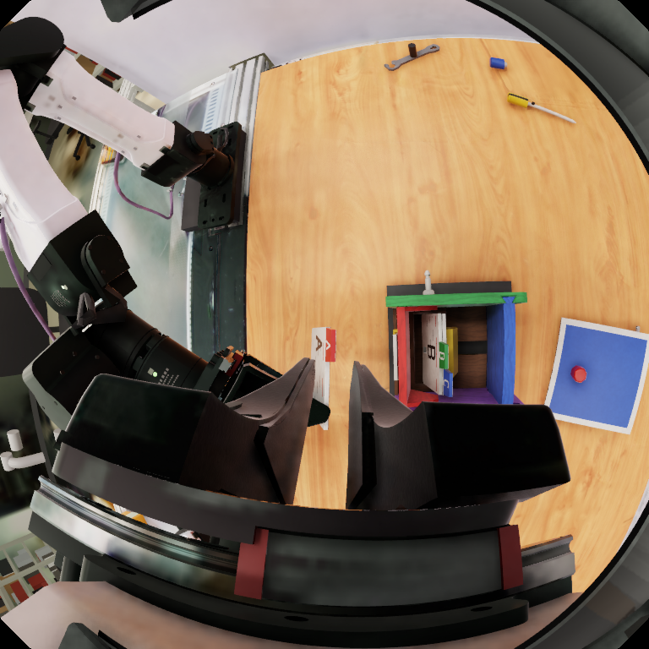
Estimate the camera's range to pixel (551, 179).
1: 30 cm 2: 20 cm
1
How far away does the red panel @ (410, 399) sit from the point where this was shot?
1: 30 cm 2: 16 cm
1
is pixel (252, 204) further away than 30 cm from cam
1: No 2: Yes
2
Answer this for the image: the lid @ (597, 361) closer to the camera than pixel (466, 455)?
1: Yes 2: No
2
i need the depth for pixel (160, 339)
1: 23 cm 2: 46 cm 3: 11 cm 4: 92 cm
1
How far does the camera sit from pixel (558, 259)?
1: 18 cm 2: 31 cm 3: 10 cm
2
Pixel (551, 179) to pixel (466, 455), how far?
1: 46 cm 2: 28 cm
1
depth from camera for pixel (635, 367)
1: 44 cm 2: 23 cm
2
